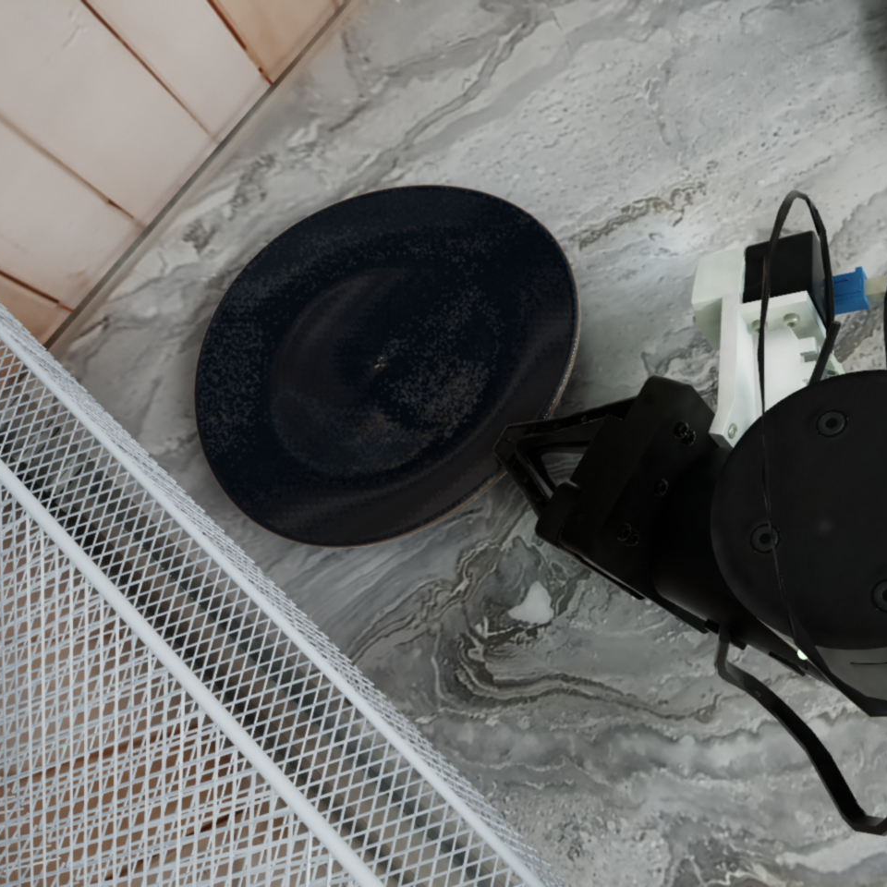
Set the gripper width for the dark plate at (420, 300): how wide is it? A rough figure will do.
About 0.20 m.

What's the distance from my viewpoint to the dark plate at (420, 300)? A rough figure will do.
About 0.37 m.

